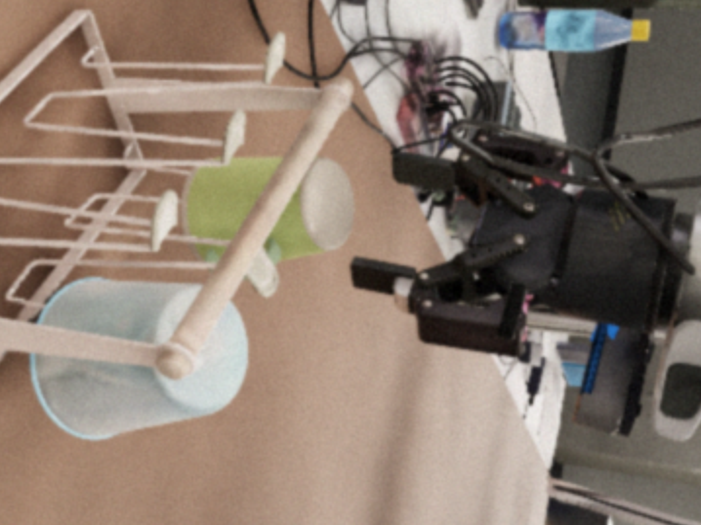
Can you tell me whether the water bottle at (522, 32) or the white cup rack at (241, 94) is closer to the camera?
the white cup rack

Give me the range from the camera to the surface at (325, 80). I need it in mm.
approximately 1050 mm

Would you say the surface at (65, 324) is behind the surface at (405, 198), depth-wise, from the camera's view? (yes/no)
no

In terms of depth, which comes first from the camera: the surface at (600, 20) or the surface at (520, 135)?
the surface at (520, 135)

Compute the depth of the surface at (63, 422) in camera coordinates. I need it in mm.
approximately 560 mm

